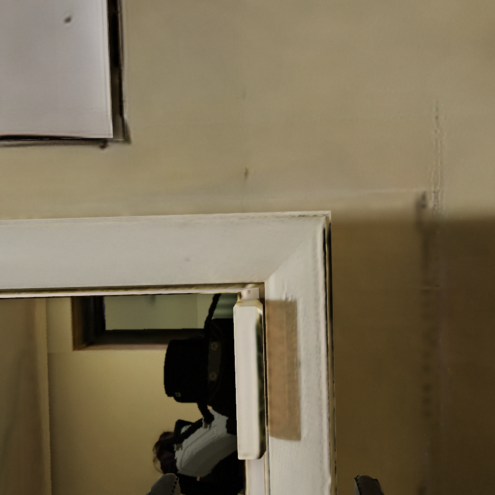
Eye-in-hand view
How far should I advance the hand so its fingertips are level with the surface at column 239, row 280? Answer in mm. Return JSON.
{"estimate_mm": 68}
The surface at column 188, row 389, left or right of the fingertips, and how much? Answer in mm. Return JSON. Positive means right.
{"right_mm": -32}
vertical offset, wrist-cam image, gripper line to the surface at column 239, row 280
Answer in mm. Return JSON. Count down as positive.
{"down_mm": -25}
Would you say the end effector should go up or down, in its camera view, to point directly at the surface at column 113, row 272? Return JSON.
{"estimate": "up"}
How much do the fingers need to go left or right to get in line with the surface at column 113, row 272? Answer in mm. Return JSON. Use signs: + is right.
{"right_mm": -59}
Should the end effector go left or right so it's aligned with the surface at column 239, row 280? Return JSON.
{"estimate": "left"}
